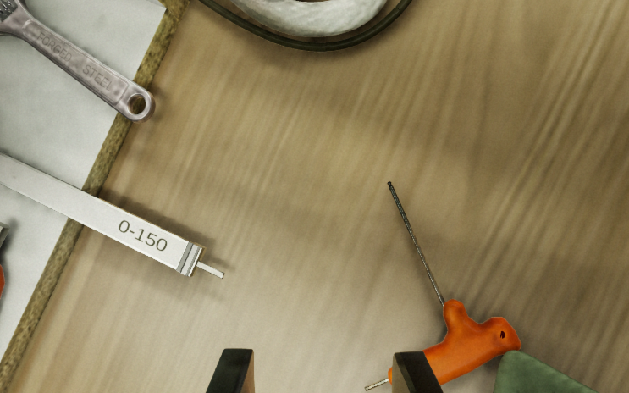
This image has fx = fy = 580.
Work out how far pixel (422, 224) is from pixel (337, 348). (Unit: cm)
About 7.5 cm.

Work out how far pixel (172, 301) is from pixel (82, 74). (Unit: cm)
About 13.2 cm.

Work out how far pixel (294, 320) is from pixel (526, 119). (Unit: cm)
About 15.1 cm.

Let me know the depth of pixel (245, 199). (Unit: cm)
About 31.0 cm.

